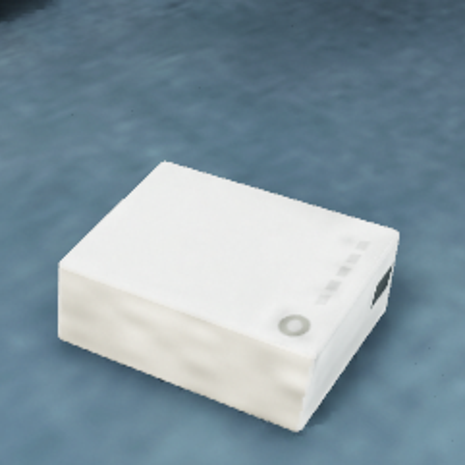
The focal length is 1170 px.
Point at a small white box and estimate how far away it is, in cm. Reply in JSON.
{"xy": [211, 298], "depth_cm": 27.9}
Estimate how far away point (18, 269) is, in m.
0.323
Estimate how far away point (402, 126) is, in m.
0.385
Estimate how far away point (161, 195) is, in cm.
30.9
